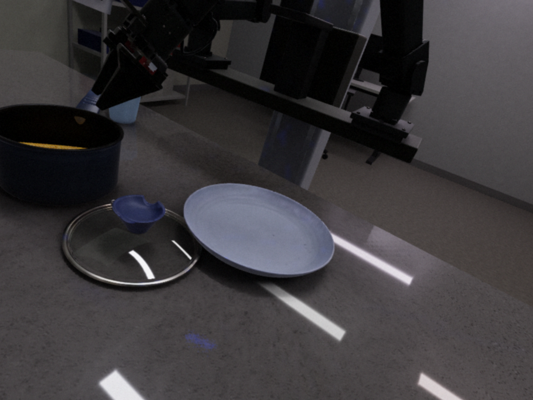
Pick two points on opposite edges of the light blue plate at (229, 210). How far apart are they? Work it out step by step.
Actual size: about 22.3 cm
Edges: (183, 206), (332, 255)
Apparent size = sqrt((332 - 183)^2 + (255 - 206)^2) = 157 px
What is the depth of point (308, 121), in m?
0.756
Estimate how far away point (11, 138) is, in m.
0.484
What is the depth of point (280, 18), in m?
0.830
